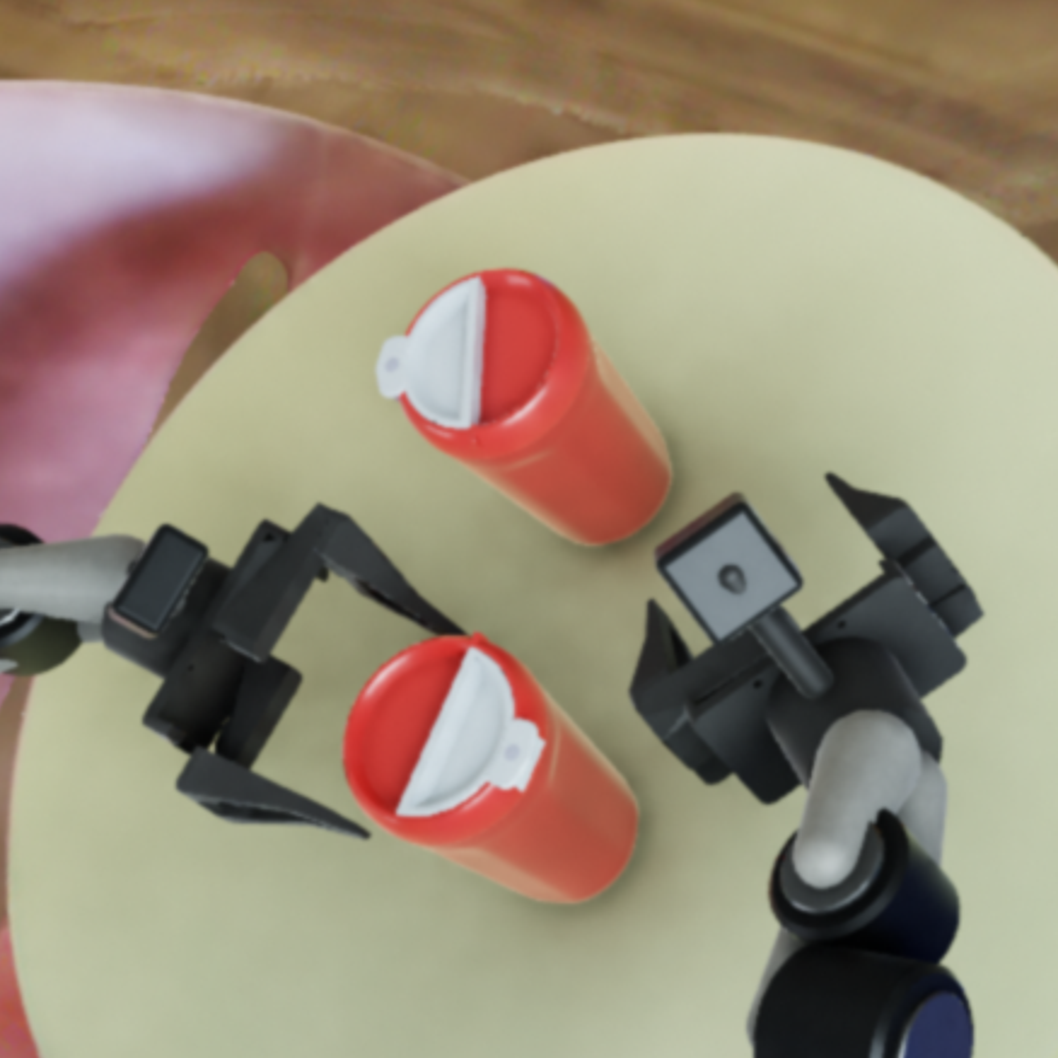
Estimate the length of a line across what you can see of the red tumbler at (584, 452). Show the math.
Actual span ≈ 7.1 cm
Endpoints: (526, 509), (638, 401)
Span in the image = √((638 - 526)² + (509 - 401)²) = 156 px
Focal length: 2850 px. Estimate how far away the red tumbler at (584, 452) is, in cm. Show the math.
Distance from the camera = focal length · actual span / span in the image = 2850 · 7.1 / 156 = 129.7 cm
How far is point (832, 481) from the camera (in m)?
1.189
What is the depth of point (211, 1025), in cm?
129.4
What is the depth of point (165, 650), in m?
1.226
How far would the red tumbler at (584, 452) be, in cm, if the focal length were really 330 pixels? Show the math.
Distance from the camera = focal length · actual span / span in the image = 330 · 7.1 / 156 = 15.0 cm
